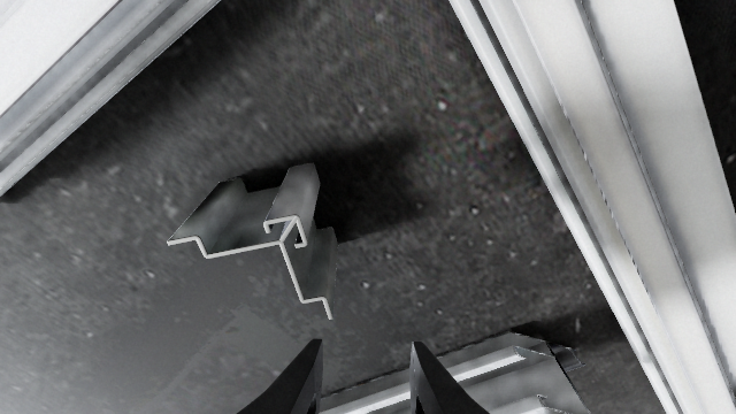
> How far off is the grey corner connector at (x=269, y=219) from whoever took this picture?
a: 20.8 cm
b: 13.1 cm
b: 13.1 cm
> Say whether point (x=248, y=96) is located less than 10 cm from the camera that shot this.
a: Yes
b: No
b: No
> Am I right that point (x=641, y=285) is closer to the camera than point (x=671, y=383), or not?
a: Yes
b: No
a: Yes
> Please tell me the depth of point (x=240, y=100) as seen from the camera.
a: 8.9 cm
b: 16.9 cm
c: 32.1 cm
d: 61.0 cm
b: 16.9 cm
